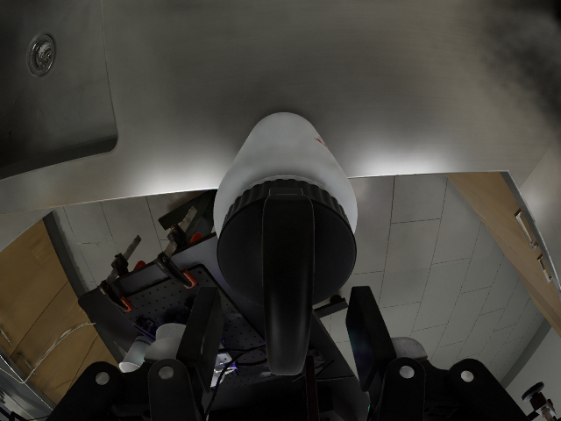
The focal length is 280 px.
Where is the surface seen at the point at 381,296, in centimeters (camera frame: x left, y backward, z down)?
(-61.2, -158.3, 51.7)

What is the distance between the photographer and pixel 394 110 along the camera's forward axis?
325mm

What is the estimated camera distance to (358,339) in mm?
92

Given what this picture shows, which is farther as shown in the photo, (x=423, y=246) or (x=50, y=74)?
(x=423, y=246)

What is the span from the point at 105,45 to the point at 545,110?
68.1cm

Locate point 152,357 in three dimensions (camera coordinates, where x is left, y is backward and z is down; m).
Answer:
(0.040, -0.074, 0.046)

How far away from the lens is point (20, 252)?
3.319ft

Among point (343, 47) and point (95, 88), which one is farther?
point (95, 88)

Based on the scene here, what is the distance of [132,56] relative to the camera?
29.3 cm

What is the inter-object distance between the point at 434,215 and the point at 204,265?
1246mm

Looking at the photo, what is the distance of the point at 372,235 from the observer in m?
1.397

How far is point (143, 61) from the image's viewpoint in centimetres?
29.7

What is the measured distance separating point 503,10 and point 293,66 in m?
0.337

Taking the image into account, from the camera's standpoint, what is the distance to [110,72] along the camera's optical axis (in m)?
0.300

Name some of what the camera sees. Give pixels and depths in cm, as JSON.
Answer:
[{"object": "cabinet door", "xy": [62, 317], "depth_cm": 127.3}]

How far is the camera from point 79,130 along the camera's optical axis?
571 mm

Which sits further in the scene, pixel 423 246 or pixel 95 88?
pixel 423 246

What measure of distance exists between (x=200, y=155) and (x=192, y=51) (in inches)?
5.33
